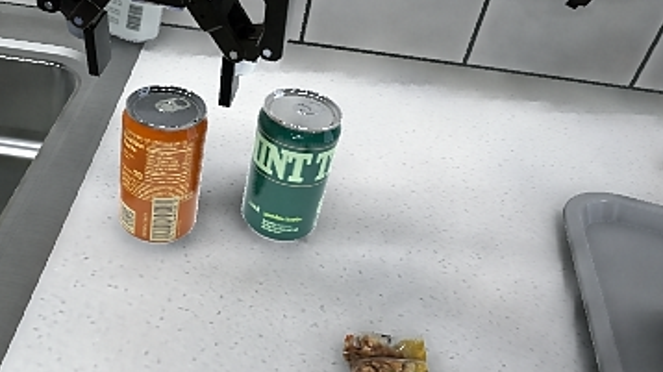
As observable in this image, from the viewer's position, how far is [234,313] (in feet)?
1.303

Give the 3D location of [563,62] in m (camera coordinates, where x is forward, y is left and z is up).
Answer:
(0.799, -0.269, 0.154)

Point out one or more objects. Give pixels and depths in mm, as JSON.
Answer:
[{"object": "green soda can", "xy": [289, 174], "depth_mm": 414}, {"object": "orange soda can", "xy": [173, 176], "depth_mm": 385}]

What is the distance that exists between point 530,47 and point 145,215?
55.6cm

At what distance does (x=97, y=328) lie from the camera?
1.178 feet

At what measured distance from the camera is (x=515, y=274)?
49.7cm

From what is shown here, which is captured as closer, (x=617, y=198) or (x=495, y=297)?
(x=495, y=297)

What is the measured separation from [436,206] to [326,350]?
0.193 meters

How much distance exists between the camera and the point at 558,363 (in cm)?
43.8

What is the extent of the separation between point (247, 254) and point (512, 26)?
48.3 centimetres

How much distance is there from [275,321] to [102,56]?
20.1cm

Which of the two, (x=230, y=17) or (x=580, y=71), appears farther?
(x=580, y=71)

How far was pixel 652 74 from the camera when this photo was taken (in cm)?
82.0

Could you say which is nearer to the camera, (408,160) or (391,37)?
(408,160)

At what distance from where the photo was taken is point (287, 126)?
39.5cm

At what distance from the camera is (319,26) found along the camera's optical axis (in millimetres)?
739

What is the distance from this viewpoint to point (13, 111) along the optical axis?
24.57 inches

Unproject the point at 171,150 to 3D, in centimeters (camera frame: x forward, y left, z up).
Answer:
(37.2, 10.3, 2.2)
